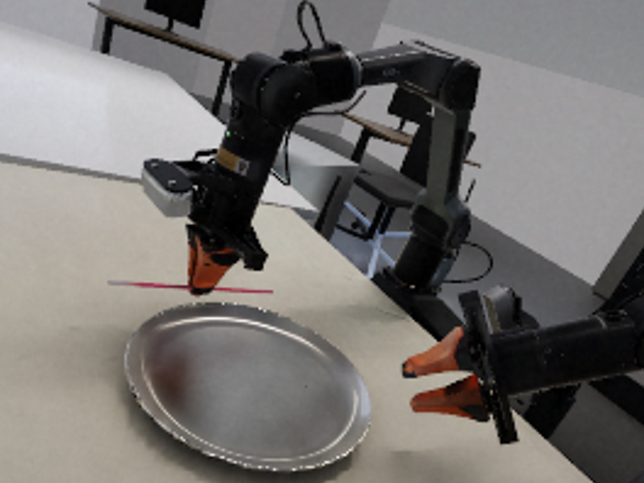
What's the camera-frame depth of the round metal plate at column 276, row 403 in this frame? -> 487 mm
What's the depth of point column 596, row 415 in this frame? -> 907 mm
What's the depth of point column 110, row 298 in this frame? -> 559 mm
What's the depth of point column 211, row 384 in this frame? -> 480 mm
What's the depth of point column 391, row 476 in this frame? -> 449 mm
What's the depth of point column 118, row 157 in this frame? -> 998 mm
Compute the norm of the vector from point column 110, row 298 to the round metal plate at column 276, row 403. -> 231 mm
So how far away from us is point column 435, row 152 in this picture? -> 740 mm
